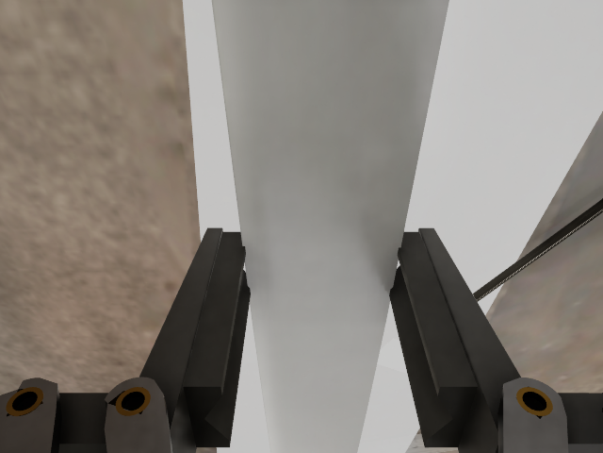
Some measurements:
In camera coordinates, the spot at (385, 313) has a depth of 6 in.
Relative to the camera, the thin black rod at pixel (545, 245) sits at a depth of 6 in.
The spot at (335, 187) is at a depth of 5 in.
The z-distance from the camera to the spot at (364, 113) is 4 in.
